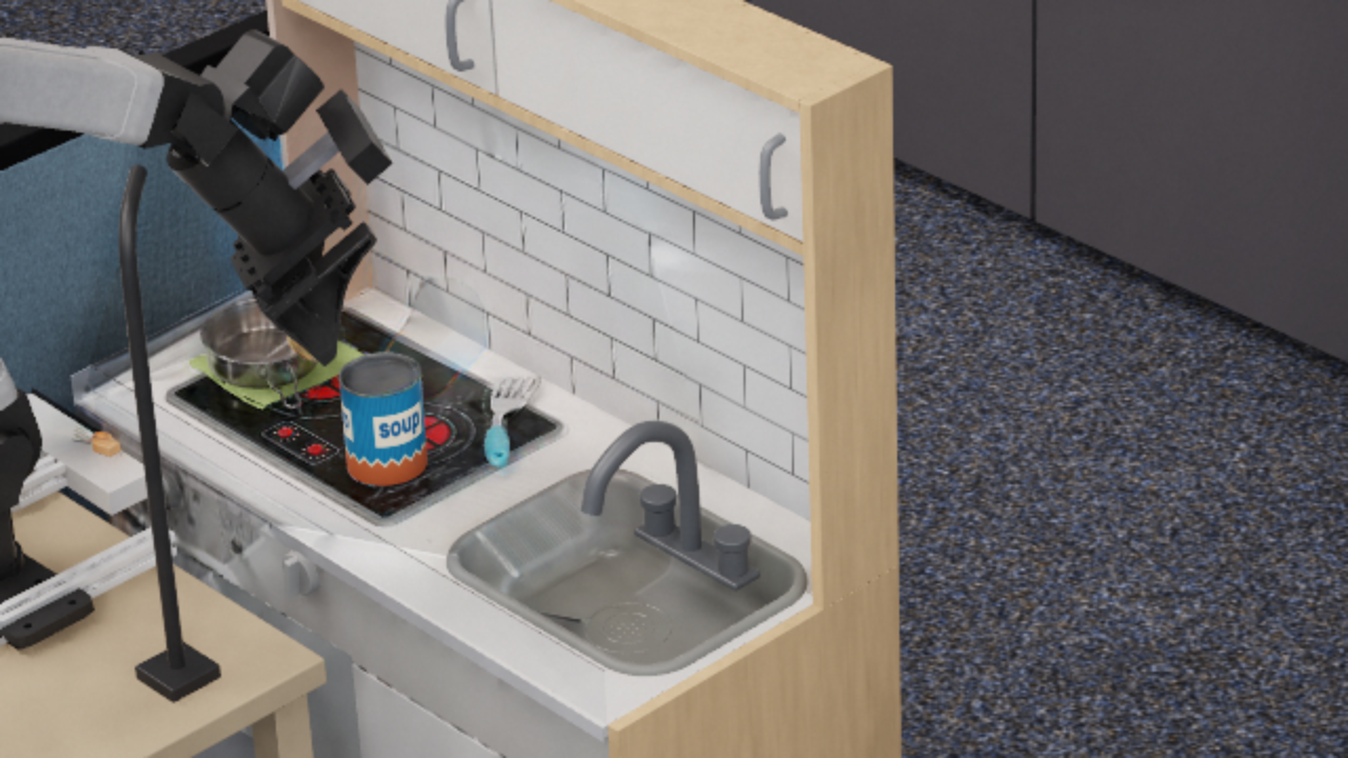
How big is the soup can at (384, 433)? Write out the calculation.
Actual size: about 10.3 cm
Endpoints: (378, 353), (389, 486)
Size in the image = sqrt((389 - 378)^2 + (486 - 353)^2) = 133 px
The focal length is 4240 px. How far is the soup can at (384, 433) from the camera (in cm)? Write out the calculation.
Distance from the camera = focal length * actual size / size in the image = 4240 * 10.3 / 133 = 328.4 cm
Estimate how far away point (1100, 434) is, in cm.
429.3
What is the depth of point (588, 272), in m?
3.311
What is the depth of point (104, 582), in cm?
310.4
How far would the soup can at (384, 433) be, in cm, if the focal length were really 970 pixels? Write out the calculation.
Distance from the camera = focal length * actual size / size in the image = 970 * 10.3 / 133 = 75.1 cm
